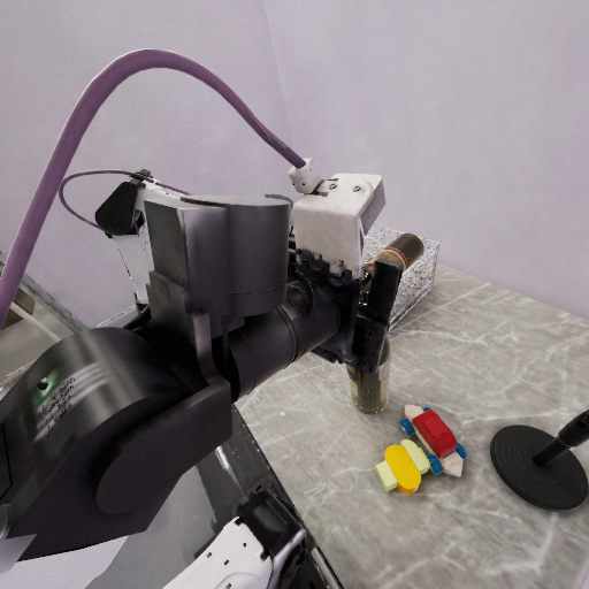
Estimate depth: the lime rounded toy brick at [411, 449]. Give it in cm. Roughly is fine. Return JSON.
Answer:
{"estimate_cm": 44}
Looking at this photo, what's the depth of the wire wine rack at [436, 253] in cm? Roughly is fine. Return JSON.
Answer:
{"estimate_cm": 66}
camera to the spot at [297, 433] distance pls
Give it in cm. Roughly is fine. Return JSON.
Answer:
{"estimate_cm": 53}
